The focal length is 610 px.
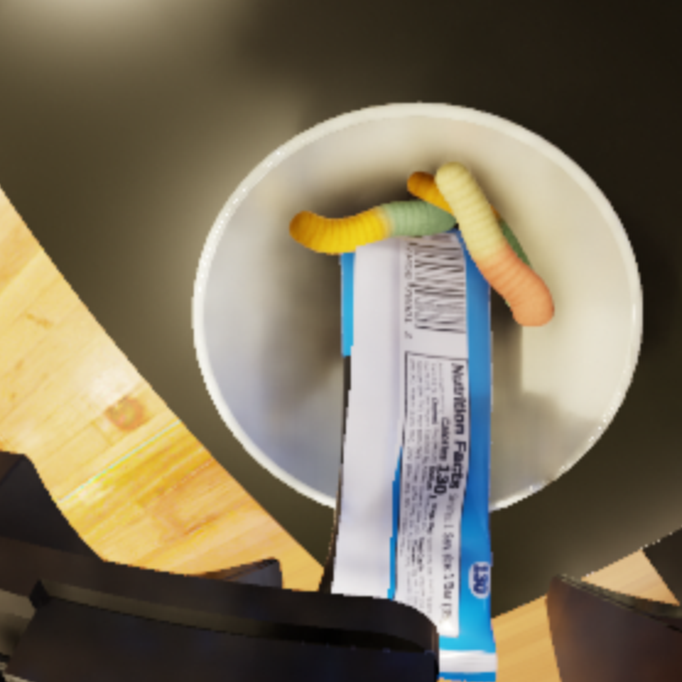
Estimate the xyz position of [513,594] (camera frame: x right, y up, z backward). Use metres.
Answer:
(0.080, -0.123, -0.265)

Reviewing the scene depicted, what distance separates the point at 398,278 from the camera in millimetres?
171

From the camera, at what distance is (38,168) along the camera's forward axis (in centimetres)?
20.8

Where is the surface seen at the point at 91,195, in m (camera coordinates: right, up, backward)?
(-0.094, 0.053, -0.210)

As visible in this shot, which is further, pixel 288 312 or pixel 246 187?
pixel 288 312

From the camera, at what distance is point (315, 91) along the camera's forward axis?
7.37 inches

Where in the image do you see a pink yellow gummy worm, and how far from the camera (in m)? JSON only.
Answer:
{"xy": [523, 290], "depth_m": 0.170}

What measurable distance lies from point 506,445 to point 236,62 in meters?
0.15

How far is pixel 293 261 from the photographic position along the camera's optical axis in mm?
186

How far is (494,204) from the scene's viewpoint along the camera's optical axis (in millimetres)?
178

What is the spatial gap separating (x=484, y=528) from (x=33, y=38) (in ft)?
0.74

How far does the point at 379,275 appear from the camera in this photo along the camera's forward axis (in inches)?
6.65

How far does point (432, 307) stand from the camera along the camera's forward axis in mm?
170

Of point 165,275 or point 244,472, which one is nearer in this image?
point 165,275

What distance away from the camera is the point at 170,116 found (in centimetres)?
19.6

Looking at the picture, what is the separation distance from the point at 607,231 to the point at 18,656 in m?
0.14

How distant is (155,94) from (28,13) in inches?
2.59

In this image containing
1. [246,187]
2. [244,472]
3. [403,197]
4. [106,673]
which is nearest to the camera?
[106,673]
